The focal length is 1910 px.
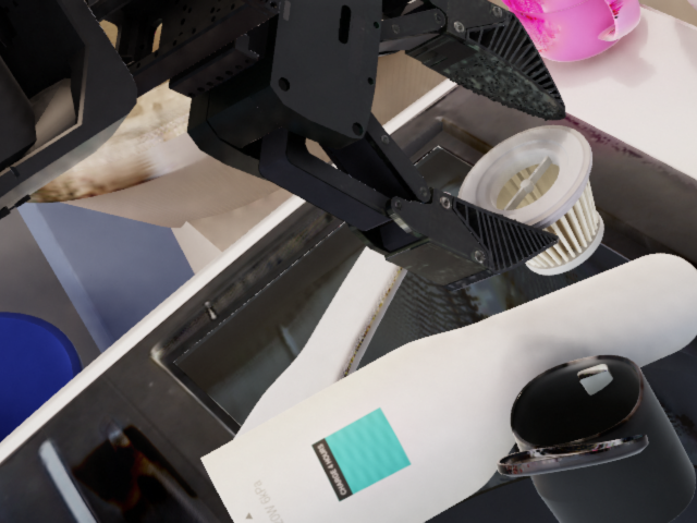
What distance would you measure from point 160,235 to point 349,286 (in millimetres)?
1115

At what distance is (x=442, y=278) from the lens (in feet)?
2.526

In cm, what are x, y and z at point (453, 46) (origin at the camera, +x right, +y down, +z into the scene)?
(4.3, -8.9, 78.7)

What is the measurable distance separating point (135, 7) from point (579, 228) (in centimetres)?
21.2

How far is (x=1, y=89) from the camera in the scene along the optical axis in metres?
0.609

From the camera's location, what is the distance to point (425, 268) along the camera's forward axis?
30.04 inches

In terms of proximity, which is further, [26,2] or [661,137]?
[661,137]

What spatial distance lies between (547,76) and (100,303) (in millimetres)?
1359

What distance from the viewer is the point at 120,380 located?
3.527 ft

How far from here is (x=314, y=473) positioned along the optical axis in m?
0.849

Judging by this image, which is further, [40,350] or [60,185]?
[40,350]

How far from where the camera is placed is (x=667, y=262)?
0.911 meters

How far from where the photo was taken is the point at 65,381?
6.645 ft

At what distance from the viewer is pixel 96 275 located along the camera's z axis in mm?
2101

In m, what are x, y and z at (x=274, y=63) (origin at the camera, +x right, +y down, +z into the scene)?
(-0.027, -0.072, 0.696)

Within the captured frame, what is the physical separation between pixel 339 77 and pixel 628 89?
0.394 meters

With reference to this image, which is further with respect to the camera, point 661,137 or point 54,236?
point 54,236
